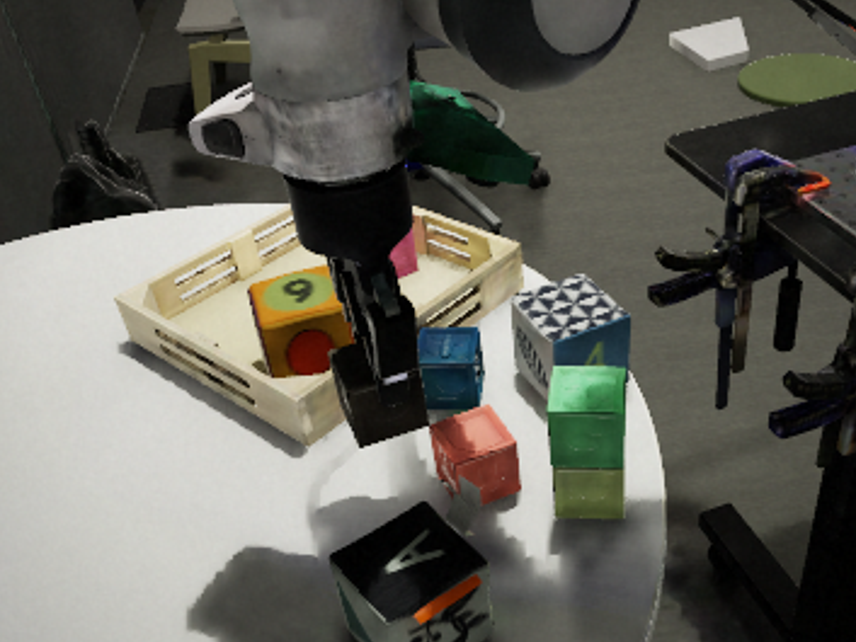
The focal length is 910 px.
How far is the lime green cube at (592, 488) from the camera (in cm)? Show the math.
Actual size ≈ 5.4 cm
Opposite edges: (553, 488), (625, 488)
Apparent size = 625 - 553 = 72 px
Distance = focal length · actual size / apparent size = 910 · 5.4 / 72 = 68.2 cm
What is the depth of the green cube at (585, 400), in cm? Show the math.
Actual size ≈ 7.5 cm
Opposite edges: (585, 365), (585, 466)
Apparent size = 466 - 365 = 101 px
Distance = focal length · actual size / apparent size = 910 · 7.5 / 101 = 67.6 cm
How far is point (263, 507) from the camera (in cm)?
74.2
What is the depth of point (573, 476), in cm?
68.2
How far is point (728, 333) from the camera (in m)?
1.063
